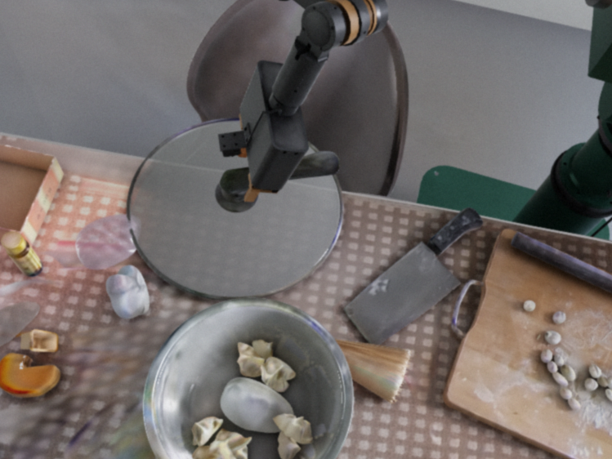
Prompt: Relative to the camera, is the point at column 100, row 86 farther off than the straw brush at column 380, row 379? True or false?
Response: true

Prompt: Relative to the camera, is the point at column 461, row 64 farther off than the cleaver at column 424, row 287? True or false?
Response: true

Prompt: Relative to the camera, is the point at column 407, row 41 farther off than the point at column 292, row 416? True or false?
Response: true

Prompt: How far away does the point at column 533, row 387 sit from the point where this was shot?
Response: 893 mm

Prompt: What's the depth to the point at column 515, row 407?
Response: 879 mm

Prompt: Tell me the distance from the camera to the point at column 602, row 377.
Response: 894 mm

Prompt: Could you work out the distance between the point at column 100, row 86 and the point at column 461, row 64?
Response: 1146 mm

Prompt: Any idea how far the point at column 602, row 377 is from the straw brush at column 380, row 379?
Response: 325 mm

